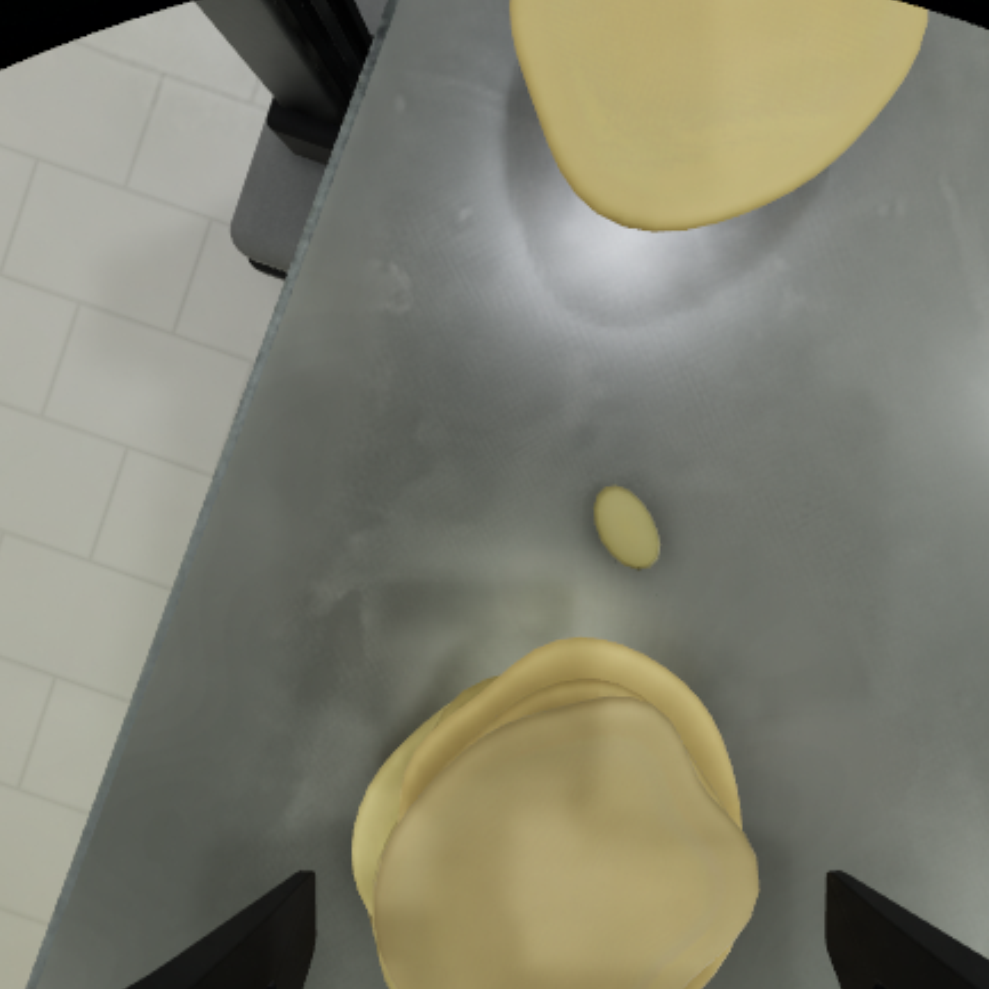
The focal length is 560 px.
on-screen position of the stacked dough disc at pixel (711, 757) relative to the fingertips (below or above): above
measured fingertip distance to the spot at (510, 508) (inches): 3
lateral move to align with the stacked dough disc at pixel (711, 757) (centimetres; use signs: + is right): +3
